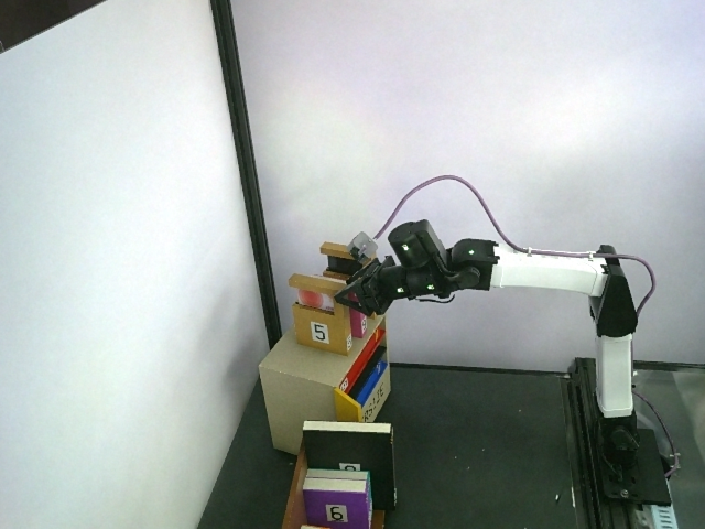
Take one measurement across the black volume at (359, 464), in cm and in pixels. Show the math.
Real size ≈ 15.6 cm
Edge pixels: (307, 463), (394, 466)
Size in the image = √((394 − 307)² + (466 − 463)²) = 87 px
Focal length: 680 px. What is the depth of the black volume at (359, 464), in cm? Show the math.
Depth = focal length × real size / size in the image = 680 × 15.6 / 87 = 121.9 cm
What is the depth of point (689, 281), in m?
1.451
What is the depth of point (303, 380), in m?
1.277
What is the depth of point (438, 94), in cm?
131.5
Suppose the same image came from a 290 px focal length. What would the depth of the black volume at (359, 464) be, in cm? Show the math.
Depth = focal length × real size / size in the image = 290 × 15.6 / 87 = 52.0 cm
